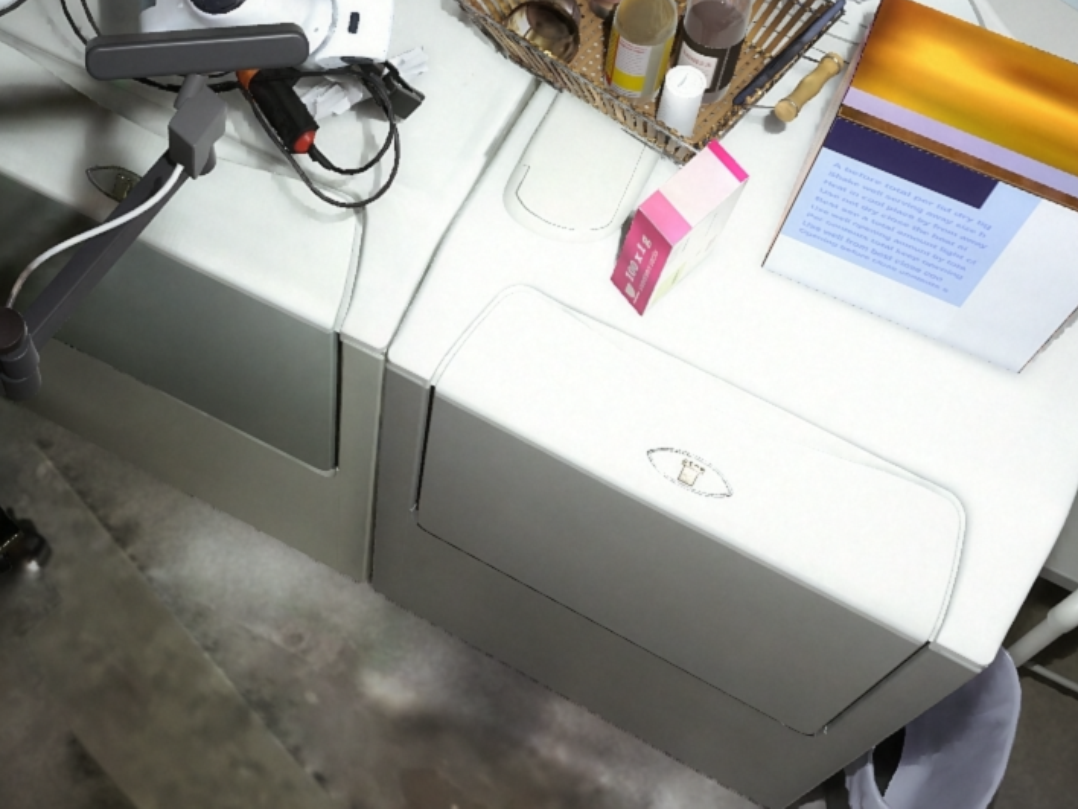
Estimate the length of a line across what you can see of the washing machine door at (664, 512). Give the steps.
Physical size ≈ 55.2 cm
Edge pixels: (433, 399), (926, 641)
Size in pixels = √((926 − 433)² + (641 − 399)²) = 549 px
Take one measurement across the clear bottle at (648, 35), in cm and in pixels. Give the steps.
Physical size ≈ 6.4 cm
Edge pixels: (612, 26), (672, 41)
Size in pixels = √((672 − 612)² + (41 − 26)²) = 62 px
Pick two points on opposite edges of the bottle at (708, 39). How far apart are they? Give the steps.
Physical size ≈ 6.5 cm
Edge pixels: (680, 33), (741, 48)
Size in pixels = √((741 − 680)² + (48 − 33)²) = 63 px
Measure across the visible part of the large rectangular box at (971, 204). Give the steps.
Physical size ≈ 30.9 cm
Edge pixels: (919, 332), (1037, 48)
Size in pixels = √((1037 − 919)² + (332 − 48)²) = 308 px
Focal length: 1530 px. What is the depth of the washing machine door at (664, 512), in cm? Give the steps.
Depth = focal length × physical size ÷ size in pixels = 1530 × 55.2 ÷ 549 = 153.8 cm
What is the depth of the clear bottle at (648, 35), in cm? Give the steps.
Depth = focal length × physical size ÷ size in pixels = 1530 × 6.4 ÷ 62 = 157.9 cm
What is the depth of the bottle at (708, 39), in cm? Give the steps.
Depth = focal length × physical size ÷ size in pixels = 1530 × 6.5 ÷ 63 = 157.9 cm
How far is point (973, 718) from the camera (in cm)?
213.8
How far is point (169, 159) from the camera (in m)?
1.24
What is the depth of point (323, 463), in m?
2.02
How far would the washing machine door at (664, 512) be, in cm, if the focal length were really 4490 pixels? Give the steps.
Depth = focal length × physical size ÷ size in pixels = 4490 × 55.2 ÷ 549 = 451.5 cm
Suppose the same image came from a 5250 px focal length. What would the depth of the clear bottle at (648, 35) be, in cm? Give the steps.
Depth = focal length × physical size ÷ size in pixels = 5250 × 6.4 ÷ 62 = 541.9 cm
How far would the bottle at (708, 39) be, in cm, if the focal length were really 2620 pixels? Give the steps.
Depth = focal length × physical size ÷ size in pixels = 2620 × 6.5 ÷ 63 = 270.3 cm
